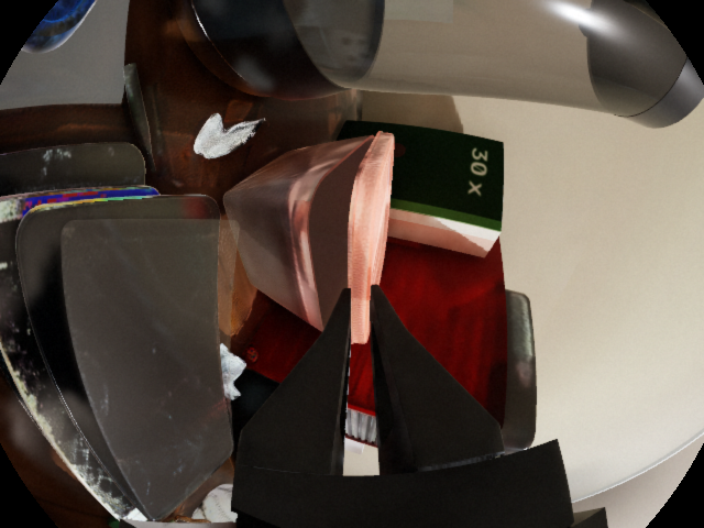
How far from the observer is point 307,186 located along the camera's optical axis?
102mm

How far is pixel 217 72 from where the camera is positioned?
93mm

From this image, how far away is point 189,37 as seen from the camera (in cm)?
7.0

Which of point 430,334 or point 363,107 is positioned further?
point 363,107

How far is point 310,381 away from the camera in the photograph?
2.38 inches

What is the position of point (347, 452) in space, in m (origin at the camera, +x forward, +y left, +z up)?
(1.095, 0.024, -0.910)

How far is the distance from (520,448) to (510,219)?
0.269 m

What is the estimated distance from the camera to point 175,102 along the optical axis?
84 millimetres

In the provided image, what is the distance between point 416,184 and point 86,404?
0.781 feet

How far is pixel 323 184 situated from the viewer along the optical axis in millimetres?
191

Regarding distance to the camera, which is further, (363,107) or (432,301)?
(363,107)

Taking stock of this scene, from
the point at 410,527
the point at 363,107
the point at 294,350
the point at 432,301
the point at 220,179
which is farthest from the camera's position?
the point at 363,107

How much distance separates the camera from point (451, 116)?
0.869 feet

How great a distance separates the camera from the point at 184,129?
0.308 feet

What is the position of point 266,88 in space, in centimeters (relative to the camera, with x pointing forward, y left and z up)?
(10.4, 4.0, 8.2)

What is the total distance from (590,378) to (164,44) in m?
0.743

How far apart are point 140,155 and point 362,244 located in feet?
0.296
